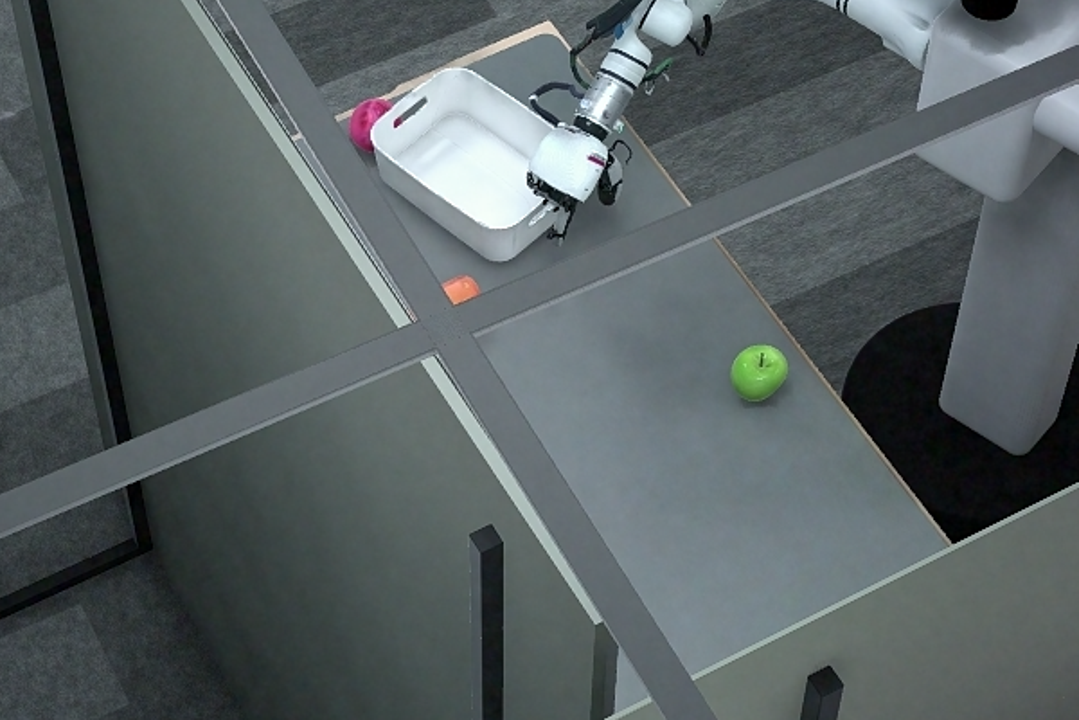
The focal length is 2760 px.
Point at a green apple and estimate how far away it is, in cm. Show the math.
Position in the image: (765, 377)
Edges: (737, 392), (778, 351)
Size in pixels = √((778 - 737)² + (392 - 351)²) = 58 px
Real size ≈ 8.1 cm
Distance from the camera = focal length × real size / size in pixels = 2760 × 8.1 / 58 = 385.4 cm
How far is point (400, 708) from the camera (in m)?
3.336
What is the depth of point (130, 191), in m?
3.569
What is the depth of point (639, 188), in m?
4.067
